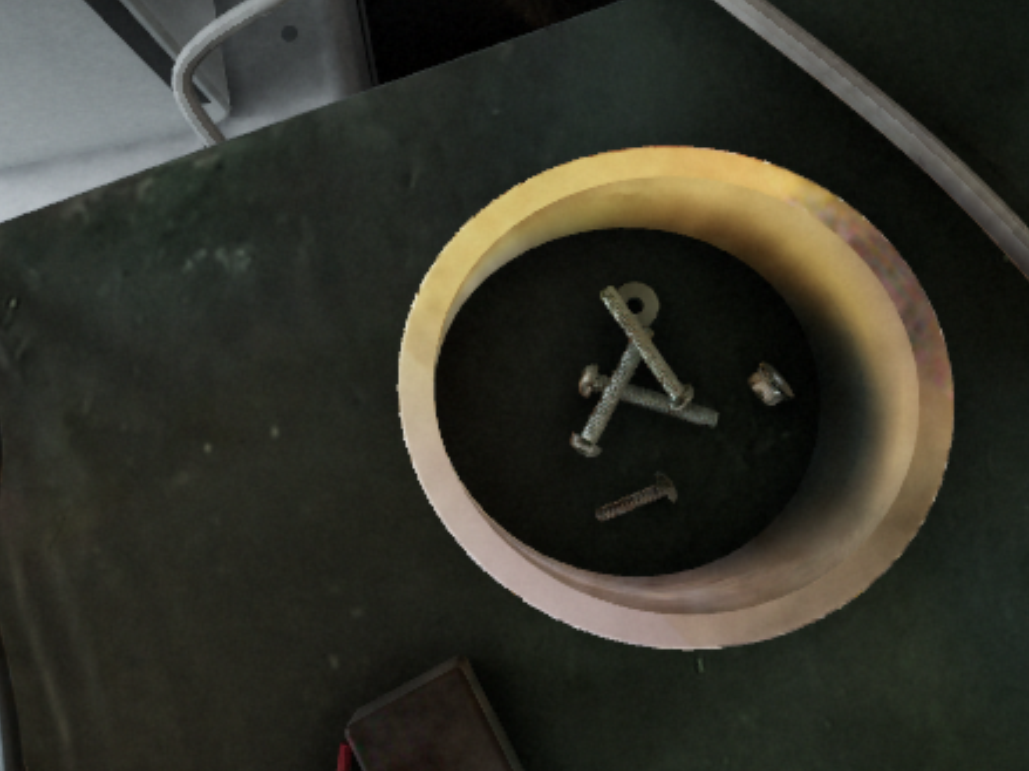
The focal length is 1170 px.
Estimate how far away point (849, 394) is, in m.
0.222
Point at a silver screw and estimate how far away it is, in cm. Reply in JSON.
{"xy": [617, 308], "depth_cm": 23.1}
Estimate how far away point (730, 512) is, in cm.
23.7
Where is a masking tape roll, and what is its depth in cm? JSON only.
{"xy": [891, 378], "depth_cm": 20.2}
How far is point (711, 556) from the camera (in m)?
0.236
